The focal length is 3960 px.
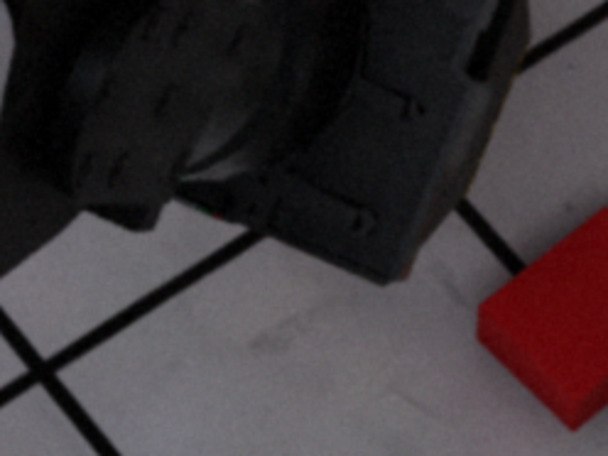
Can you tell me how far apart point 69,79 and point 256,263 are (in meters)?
0.33

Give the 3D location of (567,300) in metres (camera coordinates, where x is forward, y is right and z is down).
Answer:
(0.866, 0.058, 0.016)

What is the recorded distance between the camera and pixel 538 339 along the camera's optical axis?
2.824 feet

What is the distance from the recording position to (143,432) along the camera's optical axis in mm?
868

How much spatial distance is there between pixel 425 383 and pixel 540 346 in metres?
0.03

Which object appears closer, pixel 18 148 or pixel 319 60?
pixel 18 148

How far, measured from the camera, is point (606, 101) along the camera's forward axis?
911 mm

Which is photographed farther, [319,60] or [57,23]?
[319,60]

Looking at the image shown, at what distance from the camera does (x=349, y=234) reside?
0.74 metres

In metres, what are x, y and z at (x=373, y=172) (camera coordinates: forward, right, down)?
(0.736, 0.013, -0.010)

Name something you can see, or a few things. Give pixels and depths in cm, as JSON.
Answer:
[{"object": "red toy brick", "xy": [540, 315], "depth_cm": 86.4}]

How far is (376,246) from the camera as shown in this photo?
736 mm

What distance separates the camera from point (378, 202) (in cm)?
73.6

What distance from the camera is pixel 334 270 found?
88.8 centimetres

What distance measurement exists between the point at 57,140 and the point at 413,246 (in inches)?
6.87

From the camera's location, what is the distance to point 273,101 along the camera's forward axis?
690mm

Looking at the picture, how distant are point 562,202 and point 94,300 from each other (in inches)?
4.26
